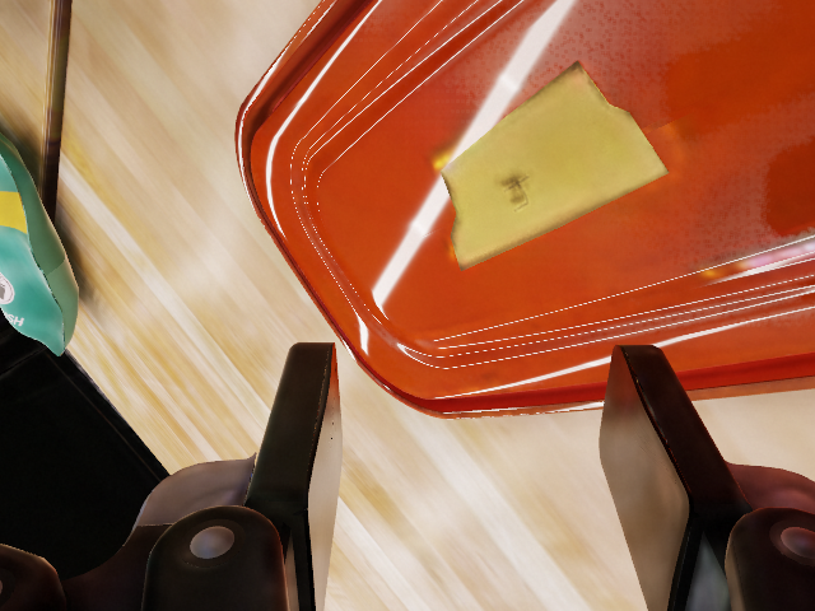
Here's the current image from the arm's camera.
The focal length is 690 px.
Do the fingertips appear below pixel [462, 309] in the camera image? yes
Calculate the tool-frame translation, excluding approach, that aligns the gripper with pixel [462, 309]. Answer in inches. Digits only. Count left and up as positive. (-0.1, -0.8)
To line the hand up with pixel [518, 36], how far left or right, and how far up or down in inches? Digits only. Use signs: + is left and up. (-0.4, 2.0)
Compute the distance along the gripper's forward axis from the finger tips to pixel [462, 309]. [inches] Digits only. 2.8
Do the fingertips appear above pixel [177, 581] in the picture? yes
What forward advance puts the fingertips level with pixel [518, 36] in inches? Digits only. 1.7
